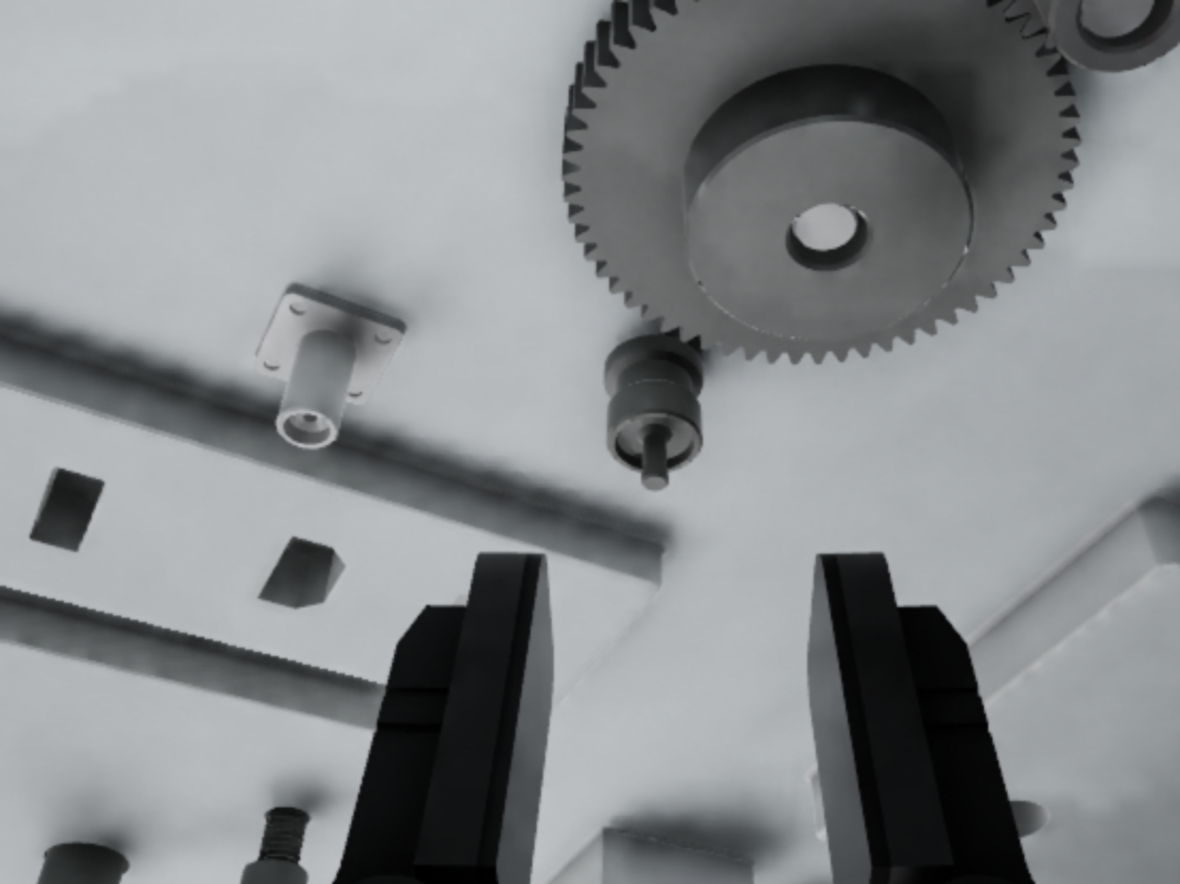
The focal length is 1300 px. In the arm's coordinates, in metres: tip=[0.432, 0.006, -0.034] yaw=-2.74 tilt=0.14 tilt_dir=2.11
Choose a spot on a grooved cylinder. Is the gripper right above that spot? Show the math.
Grooved cylinder: pixel (640, 416)
Spot straight below the gripper: (672, 321)
Offset right in the image ≈ -0.005 m
Offset up in the image ≈ -0.013 m
Image right, in the arm's axes = (cos(yaw), sin(yaw)) = (cos(-2.74), sin(-2.74)) = (-0.920, -0.391)
Image up, in the arm's axes = (-sin(yaw), cos(yaw)) = (0.391, -0.920)
Move = offset right × image right + offset up × image up = -0.005 × (-0.920, -0.391) + (-0.013) × (0.391, -0.920) = (0.000, 0.014) m
Goal = tip + move = (0.432, 0.006) + (0.000, 0.014) = (0.432, 0.020) m
Distance to move = √(0.000² + 0.014²) = 0.014 m
Lined up (within 0.02 m)? 0.014 < 0.02, so yes
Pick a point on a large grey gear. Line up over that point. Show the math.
Large grey gear: pixel (782, 41)
Spot straight below the gripper: (672, 321)
Offset right in the image ≈ 0.013 m
Offset up in the image ≈ 0.042 m
Image right, in the arm's axes = (cos(yaw), sin(yaw)) = (cos(-2.74), sin(-2.74)) = (-0.920, -0.391)
Image up, in the arm's axes = (-sin(yaw), cos(yaw)) = (0.391, -0.920)
Move = offset right × image right + offset up × image up = 0.013 × (-0.920, -0.391) + 0.042 × (0.391, -0.920) = (0.004, -0.044) m
Goal = tip + move = (0.432, 0.006) + (0.004, -0.044) = (0.436, -0.038) m
Distance to move = √(0.004² + (-0.044)²) = 0.044 m
Lined up before moving (within 0.02 m)? 0.044 ≥ 0.02, so no
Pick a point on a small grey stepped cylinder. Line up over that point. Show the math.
Small grey stepped cylinder: pixel (265, 872)
Spot straight below the gripper: (672, 321)
Offset right in the image ≈ -0.080 m
Offset up in the image ≈ -0.132 m
Image right, in the arm's axes = (cos(yaw), sin(yaw)) = (cos(-2.74), sin(-2.74)) = (-0.920, -0.391)
Image up, in the arm's axes = (-sin(yaw), cos(yaw)) = (0.391, -0.920)
Move = offset right × image right + offset up × image up = -0.080 × (-0.920, -0.391) + (-0.132) × (0.391, -0.920) = (0.022, 0.153) m
Goal = tip + move = (0.432, 0.006) + (0.022, 0.153) = (0.454, 0.159) m
Distance to move = √(0.022² + 0.153²) = 0.155 m
Lined up before moving (within 0.02 m)? 0.155 ≥ 0.02, so no
